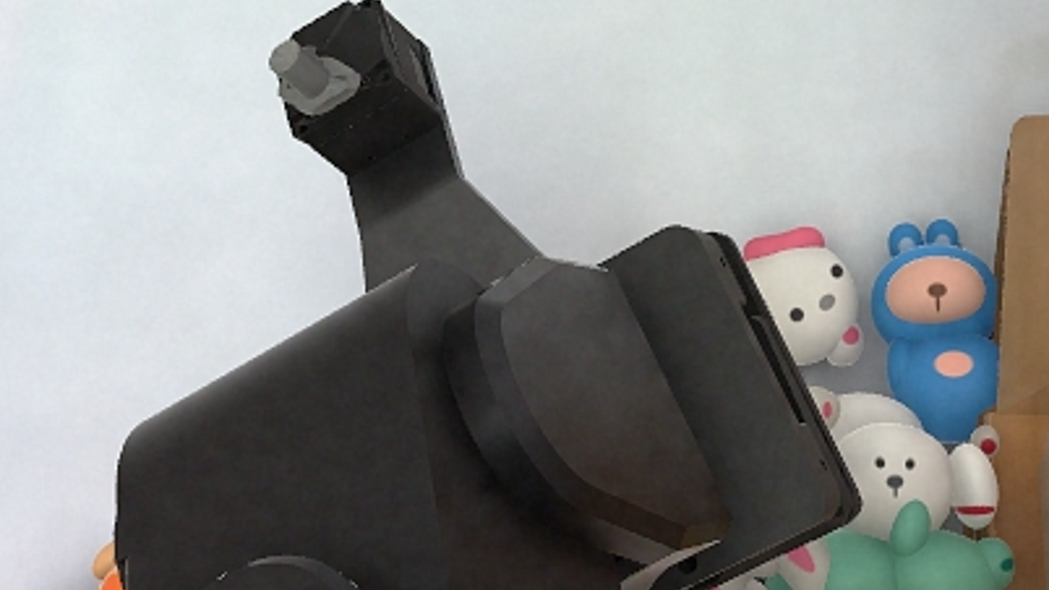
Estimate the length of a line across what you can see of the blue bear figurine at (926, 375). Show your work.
Actual size ~ 2.8 cm
Opposite edges: (887, 377), (998, 372)
Size in pixels = sqrt((998 - 887)**2 + (377 - 372)**2) = 111 px
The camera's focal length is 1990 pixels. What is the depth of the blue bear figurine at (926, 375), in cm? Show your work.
Depth = focal length * actual size / size in pixels = 1990 * 2.8 / 111 = 50.2 cm
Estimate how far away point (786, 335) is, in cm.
52.4
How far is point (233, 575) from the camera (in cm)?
27.3
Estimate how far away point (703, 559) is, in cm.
38.8
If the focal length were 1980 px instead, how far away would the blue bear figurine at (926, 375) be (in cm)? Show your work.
Depth = focal length * actual size / size in pixels = 1980 * 2.8 / 111 = 49.9 cm
